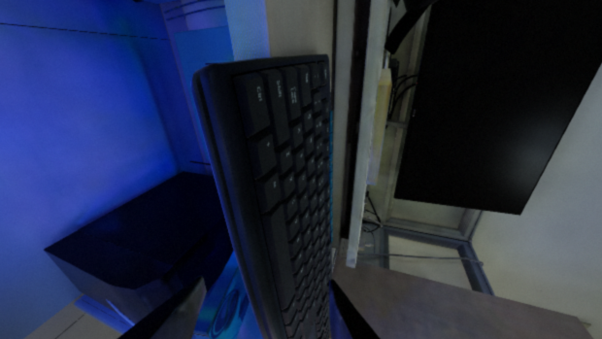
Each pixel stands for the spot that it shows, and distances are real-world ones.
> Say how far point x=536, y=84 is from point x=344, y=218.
Somewhere around 52.4 cm.
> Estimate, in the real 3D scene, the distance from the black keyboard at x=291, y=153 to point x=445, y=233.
Around 88.5 cm, point to point.
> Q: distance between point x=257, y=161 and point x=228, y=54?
They're about 79.4 cm apart.
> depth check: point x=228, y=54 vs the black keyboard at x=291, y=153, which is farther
That's point x=228, y=54.
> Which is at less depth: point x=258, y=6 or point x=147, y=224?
The closer one is point x=258, y=6.
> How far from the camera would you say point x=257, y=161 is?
It's about 10.8 cm away.
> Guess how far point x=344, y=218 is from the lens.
Somewhere near 38.2 cm.
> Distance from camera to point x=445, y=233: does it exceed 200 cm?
nope
